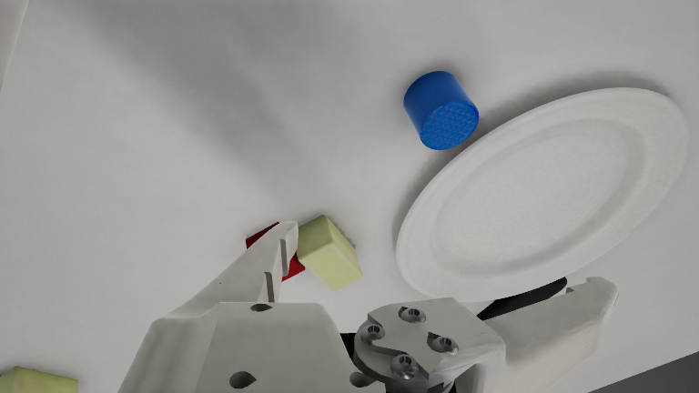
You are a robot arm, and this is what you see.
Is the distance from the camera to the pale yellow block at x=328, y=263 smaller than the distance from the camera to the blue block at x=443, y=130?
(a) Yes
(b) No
(b)
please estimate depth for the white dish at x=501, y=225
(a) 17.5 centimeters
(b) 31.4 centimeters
(b)
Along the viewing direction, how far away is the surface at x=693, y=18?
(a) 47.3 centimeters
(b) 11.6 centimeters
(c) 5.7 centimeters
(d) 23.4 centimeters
(d)
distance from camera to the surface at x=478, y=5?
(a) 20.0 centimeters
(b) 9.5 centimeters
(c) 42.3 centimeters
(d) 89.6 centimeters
(a)
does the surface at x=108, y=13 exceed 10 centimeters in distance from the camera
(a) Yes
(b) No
(a)
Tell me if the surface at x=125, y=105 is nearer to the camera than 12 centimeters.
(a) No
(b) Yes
(a)
